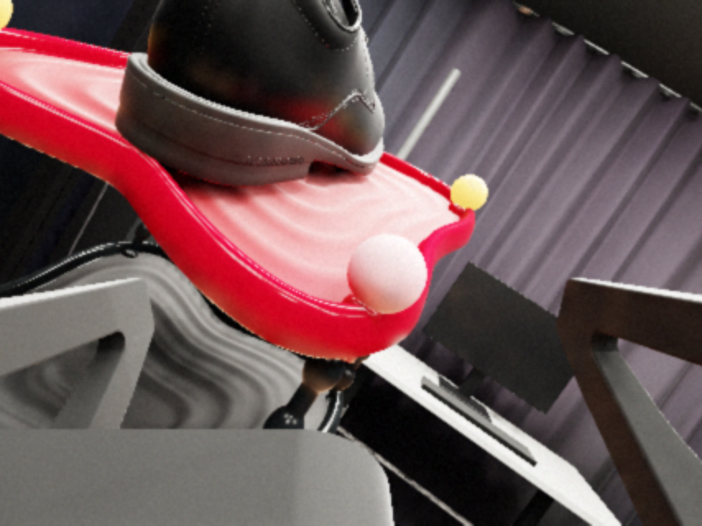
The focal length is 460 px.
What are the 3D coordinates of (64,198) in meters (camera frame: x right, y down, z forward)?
(-0.836, -0.190, 1.308)

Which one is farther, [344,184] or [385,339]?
[344,184]

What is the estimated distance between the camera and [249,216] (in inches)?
8.53

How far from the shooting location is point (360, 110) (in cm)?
30.0

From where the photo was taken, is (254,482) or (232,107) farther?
(232,107)

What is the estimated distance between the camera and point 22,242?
4.146 ft

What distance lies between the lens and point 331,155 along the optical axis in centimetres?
27.9

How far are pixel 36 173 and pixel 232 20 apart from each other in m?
1.370

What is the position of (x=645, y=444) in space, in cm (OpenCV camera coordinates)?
(5.3, 3.3, 8.5)

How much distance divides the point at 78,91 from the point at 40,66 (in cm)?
2.9

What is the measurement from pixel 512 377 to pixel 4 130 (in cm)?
178.0

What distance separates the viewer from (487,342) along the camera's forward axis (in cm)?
174.8

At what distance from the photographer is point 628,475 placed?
87 mm

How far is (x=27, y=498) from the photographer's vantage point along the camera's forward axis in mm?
25

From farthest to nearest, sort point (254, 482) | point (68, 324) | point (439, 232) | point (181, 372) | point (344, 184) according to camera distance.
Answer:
point (181, 372), point (344, 184), point (439, 232), point (68, 324), point (254, 482)

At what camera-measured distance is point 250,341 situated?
1.392 ft

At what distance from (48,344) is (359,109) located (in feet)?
0.842
